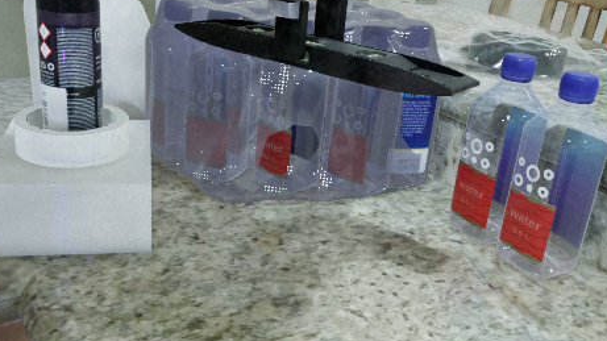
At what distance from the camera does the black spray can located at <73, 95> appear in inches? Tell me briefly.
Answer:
I'd say 22.3 inches.
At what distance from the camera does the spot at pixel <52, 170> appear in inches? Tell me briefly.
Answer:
I'd say 21.9 inches.
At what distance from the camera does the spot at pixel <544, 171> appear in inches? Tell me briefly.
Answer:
I'd say 22.1 inches.
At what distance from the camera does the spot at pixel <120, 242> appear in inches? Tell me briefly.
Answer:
I'd say 22.3 inches.
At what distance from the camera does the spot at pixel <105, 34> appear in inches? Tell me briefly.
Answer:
I'd say 29.6 inches.
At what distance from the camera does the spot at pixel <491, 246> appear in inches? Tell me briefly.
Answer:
I'd say 25.3 inches.
